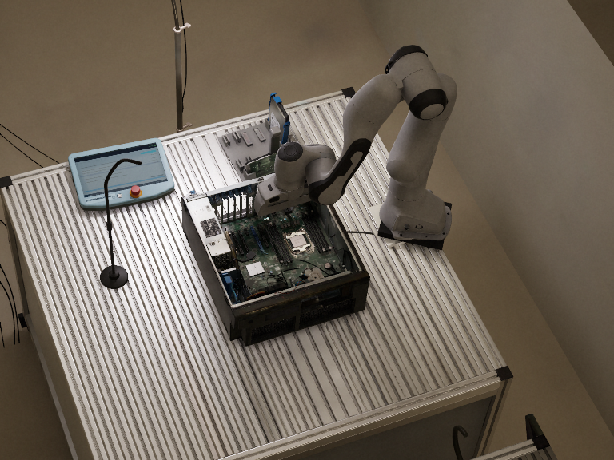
Q: I'm wondering how far the spot at (9, 143) is from the spot at (269, 457). In m, please.
A: Roughly 2.26 meters.
Q: I'm wondering how far the spot at (484, 101) is from the spot at (381, 198). In m, please.
A: Roughly 0.97 meters.
Q: I'm wondering how far the spot at (501, 422) is from the spot at (412, 61). In m, please.
A: Roughly 1.69 meters.
Q: Is it more than 2 meters from the camera to the spot at (9, 143)? Return a boolean.
A: True
Q: Is the distance from the camera to the spot at (412, 61) smaller than the distance from the camera to the spot at (501, 422)? Return a boolean.
A: True
Q: Estimate how far from the lens the spot at (484, 101) is. In m, please.
A: The camera is 5.20 meters from the spot at (484, 101).
